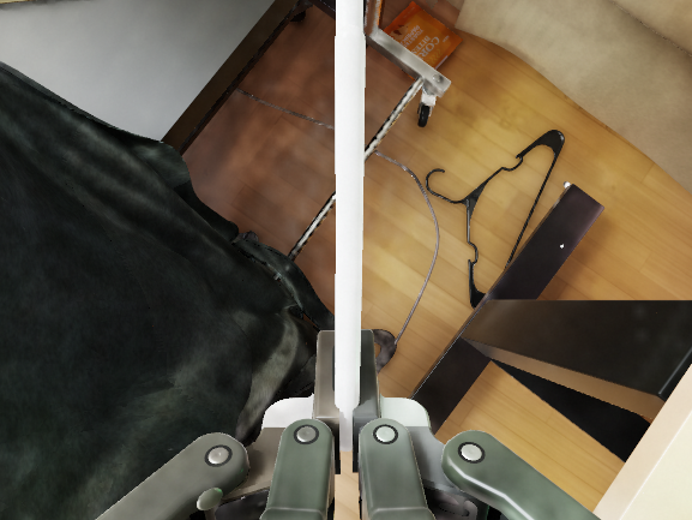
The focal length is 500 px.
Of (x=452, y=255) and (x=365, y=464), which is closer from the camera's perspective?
(x=365, y=464)

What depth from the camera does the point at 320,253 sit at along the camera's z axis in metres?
1.02

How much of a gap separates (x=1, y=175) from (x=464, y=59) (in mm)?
939

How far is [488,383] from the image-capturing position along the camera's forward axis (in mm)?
1008

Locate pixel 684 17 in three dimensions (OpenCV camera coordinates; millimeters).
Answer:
(449, -320, 675)

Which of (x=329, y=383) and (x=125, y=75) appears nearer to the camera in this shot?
(x=329, y=383)

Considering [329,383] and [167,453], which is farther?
[167,453]

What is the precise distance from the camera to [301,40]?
1059 millimetres

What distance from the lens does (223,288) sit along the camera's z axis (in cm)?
69.5

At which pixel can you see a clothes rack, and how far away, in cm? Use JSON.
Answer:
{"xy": [390, 46], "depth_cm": 92.9}

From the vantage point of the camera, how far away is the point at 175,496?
0.317ft

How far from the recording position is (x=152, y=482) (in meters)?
0.10

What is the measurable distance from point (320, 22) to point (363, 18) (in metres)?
0.17

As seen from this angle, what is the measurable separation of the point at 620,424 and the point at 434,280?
434 mm

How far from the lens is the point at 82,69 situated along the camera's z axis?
1.909 feet

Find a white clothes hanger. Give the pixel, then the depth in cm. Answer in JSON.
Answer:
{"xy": [348, 328], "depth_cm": 11.4}

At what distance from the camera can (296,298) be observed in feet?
2.82

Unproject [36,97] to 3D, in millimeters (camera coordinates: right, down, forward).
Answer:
(-271, -141, 439)

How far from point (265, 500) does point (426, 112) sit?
97.3 cm
